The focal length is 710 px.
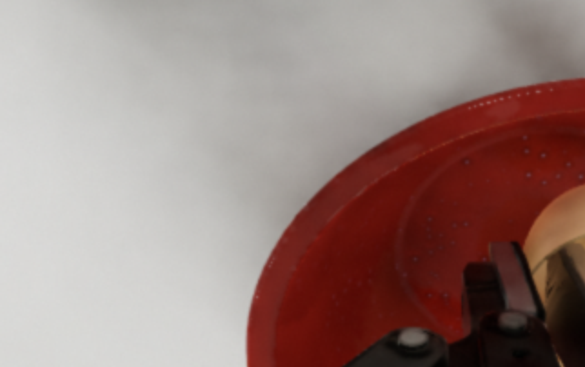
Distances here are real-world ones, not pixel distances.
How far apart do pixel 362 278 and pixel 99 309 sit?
0.320ft

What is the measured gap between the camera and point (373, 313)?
22.7 cm

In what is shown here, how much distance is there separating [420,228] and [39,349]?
0.150 metres

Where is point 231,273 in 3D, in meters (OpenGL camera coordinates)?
(-0.020, -0.030, -0.241)

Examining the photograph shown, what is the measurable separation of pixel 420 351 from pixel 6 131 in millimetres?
156

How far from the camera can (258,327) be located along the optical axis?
17.5 cm

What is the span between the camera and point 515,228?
21.1 cm

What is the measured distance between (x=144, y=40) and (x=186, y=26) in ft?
0.042

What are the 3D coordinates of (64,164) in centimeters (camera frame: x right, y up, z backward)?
(-6.8, 0.6, -22.7)

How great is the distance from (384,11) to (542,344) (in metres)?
0.104

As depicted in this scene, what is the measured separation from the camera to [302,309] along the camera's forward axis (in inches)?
7.72

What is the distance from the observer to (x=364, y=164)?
146mm

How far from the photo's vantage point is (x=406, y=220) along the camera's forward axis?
0.217 metres

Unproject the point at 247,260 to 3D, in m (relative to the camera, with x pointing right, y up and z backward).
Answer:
(-0.014, -0.026, -0.238)

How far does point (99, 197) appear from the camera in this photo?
232 millimetres

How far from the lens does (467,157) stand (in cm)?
20.2

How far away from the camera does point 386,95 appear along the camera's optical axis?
0.199m

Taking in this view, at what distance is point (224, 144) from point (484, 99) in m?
0.098
